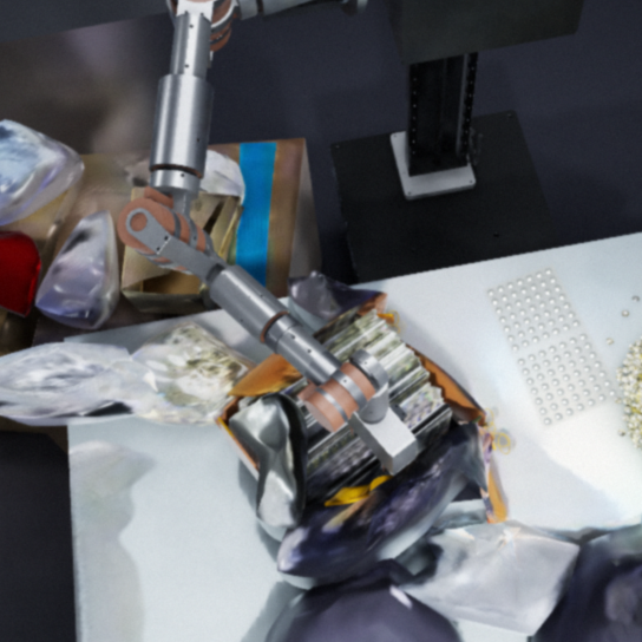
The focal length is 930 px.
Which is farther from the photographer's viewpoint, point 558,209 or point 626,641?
point 558,209

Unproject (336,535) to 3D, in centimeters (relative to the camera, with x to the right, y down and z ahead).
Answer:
(2.3, 30.9, 133.0)

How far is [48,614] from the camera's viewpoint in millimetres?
2202

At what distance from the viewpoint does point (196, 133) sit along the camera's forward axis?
1.218 m

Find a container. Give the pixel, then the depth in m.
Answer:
(256, 428), 1.424 m

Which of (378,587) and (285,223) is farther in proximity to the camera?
(285,223)

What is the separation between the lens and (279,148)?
2106 mm

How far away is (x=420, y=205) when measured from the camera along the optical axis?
220.3 centimetres

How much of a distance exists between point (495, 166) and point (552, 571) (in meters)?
1.153

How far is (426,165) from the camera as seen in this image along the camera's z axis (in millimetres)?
2187

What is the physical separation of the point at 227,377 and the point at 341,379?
0.461 metres

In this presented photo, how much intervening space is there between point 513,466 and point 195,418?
0.531 metres

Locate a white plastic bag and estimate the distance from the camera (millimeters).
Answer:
[489,568], 1368 millimeters

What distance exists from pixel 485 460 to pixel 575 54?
181.2cm

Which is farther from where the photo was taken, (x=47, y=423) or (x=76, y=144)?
(x=76, y=144)

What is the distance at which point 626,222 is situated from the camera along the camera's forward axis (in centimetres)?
258.0

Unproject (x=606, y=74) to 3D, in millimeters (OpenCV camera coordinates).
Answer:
(860, -742, 2821)

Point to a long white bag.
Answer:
[7, 390]

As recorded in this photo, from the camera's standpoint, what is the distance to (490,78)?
284.7 centimetres

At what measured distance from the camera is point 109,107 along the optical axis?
2905 millimetres
